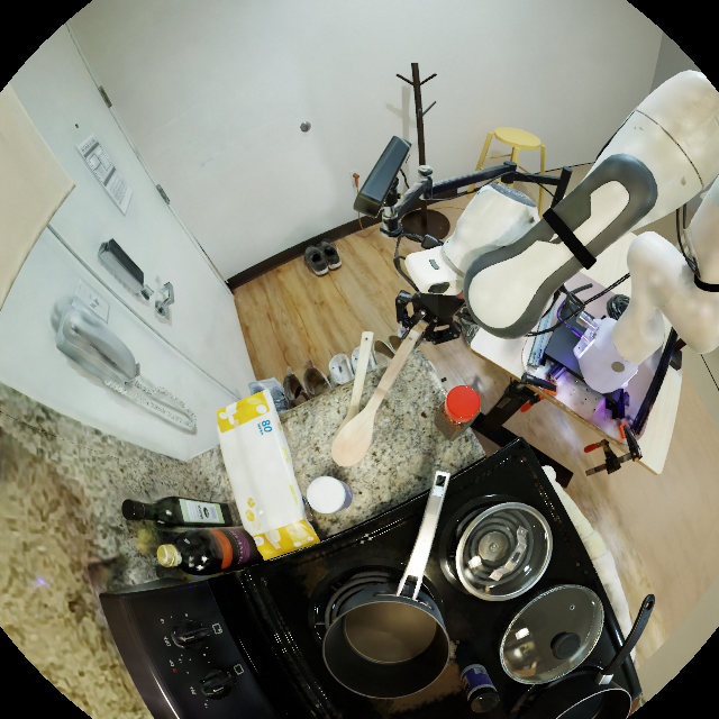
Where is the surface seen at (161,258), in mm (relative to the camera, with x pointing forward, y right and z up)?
(971, -761, 386)

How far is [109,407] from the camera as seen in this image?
454 mm

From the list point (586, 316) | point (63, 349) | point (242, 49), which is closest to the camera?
point (63, 349)

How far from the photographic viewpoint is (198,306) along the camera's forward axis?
121.7 centimetres

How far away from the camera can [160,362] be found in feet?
2.384

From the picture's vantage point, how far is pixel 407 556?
1.446 feet

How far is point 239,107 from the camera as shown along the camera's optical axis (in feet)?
3.565

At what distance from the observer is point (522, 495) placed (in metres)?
0.453

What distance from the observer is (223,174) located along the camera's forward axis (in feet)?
4.453

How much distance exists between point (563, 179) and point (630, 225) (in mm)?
512

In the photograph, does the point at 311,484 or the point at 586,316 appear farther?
the point at 586,316

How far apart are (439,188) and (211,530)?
73.6 cm

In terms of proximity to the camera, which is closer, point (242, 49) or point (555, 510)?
point (555, 510)

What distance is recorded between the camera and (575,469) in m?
1.199

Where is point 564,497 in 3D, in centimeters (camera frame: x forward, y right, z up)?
(48.0, 41.1, -27.6)

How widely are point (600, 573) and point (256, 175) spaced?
2.120 m

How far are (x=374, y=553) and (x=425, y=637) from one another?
183mm
